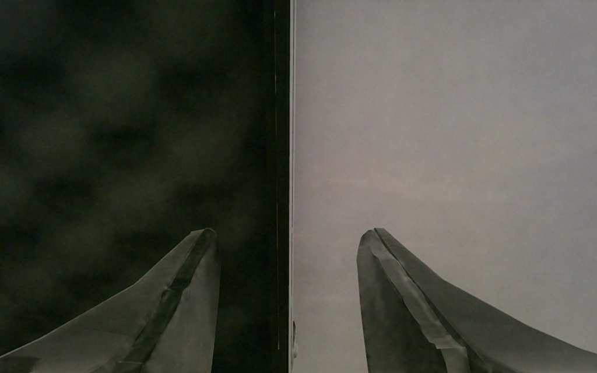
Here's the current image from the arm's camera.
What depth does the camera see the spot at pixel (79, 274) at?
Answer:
7.0 in
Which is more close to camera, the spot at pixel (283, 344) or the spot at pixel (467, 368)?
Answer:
the spot at pixel (467, 368)
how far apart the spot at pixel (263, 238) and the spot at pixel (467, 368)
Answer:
3.7 in
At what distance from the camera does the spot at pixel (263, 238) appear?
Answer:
6.6 in
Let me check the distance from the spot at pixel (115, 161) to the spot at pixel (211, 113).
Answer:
1.0 in
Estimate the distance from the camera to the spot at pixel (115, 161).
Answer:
6.3 in
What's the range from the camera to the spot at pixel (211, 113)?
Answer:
5.9 in
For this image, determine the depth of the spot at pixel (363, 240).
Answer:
5.6 in
